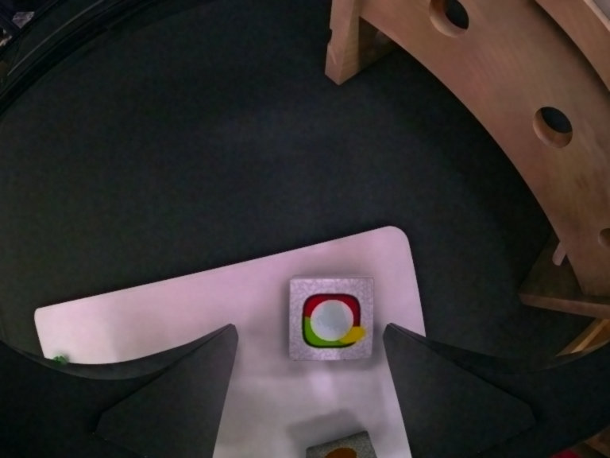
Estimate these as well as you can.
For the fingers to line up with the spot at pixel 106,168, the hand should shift 0.139 metres to the left.
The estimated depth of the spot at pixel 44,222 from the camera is 0.141 metres.
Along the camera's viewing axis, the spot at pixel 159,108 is 0.149 metres out.
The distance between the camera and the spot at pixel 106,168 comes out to 0.145 metres.
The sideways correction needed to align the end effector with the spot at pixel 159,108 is 0.101 metres to the left.
